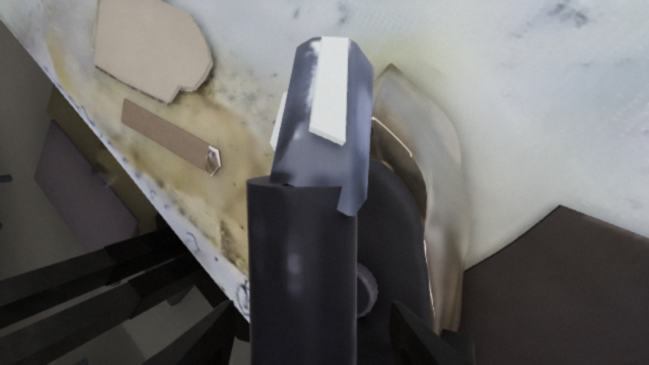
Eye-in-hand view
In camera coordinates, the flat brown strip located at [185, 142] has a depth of 0.25 m.
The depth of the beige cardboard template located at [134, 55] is 0.26 m.
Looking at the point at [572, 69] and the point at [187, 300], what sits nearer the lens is the point at [572, 69].
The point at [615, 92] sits 0.13 m from the camera.
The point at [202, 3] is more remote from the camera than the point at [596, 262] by 0.08 m.
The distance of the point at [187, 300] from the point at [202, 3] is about 1.57 m.
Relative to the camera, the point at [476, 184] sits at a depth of 0.16 m.
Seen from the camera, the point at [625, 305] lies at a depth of 0.14 m.
